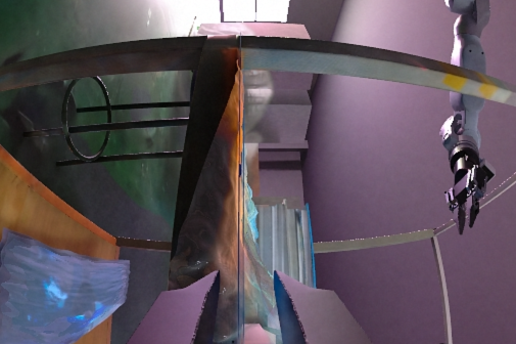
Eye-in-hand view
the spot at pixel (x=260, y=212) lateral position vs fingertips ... Right by 3 centimetres
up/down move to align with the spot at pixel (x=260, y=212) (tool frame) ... Down by 5 centimetres
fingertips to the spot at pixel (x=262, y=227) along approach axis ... 41 centimetres
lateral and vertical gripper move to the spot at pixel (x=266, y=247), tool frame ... Right by 4 centimetres, down by 11 centimetres
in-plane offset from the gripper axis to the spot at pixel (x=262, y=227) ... Right by 3 centimetres, down by 8 centimetres
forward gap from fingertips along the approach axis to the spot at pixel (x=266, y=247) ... 39 centimetres
